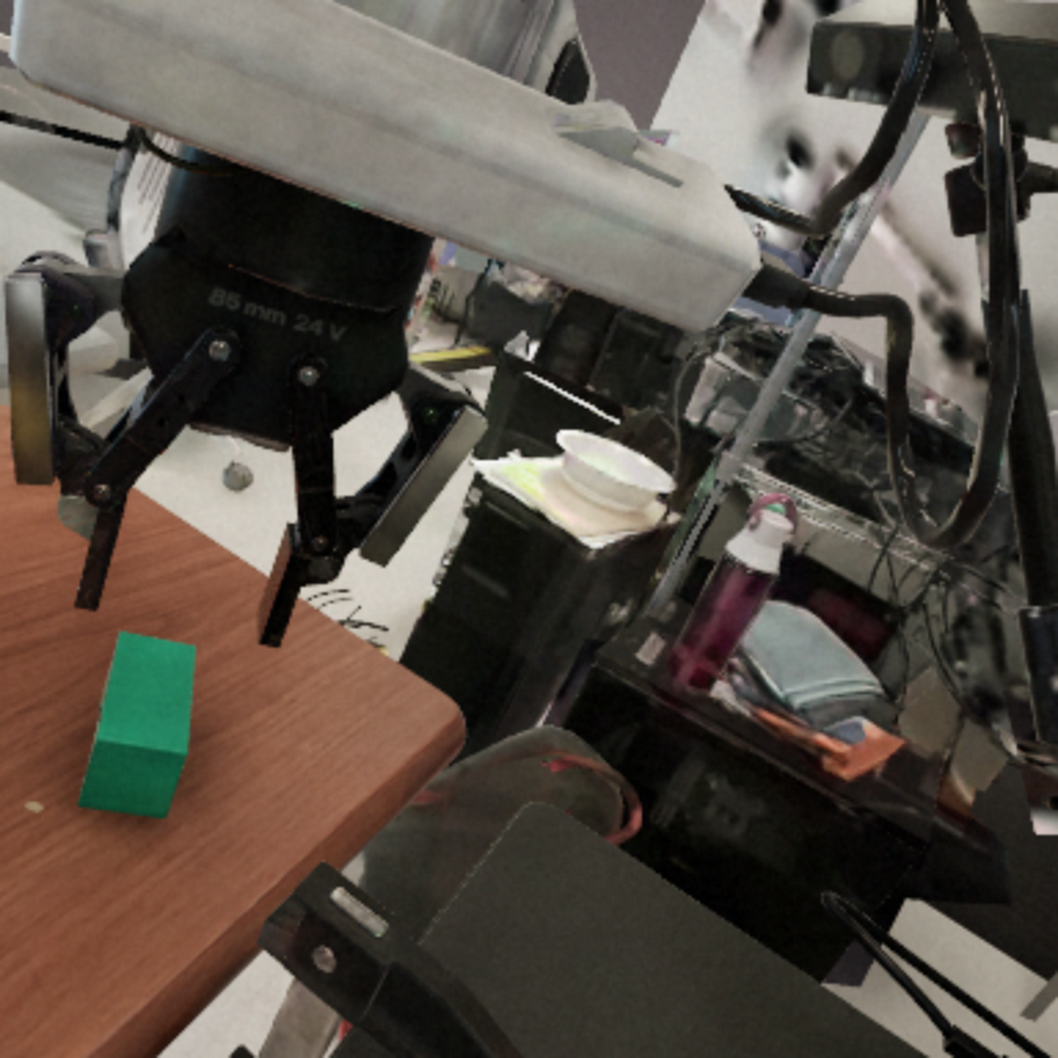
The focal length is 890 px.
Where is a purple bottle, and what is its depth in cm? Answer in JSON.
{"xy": [764, 549], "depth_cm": 112.4}
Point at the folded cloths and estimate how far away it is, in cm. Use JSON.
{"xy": [783, 659], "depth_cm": 122.0}
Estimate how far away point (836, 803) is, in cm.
109.5
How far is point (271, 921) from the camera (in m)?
0.255
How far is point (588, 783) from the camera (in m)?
1.096
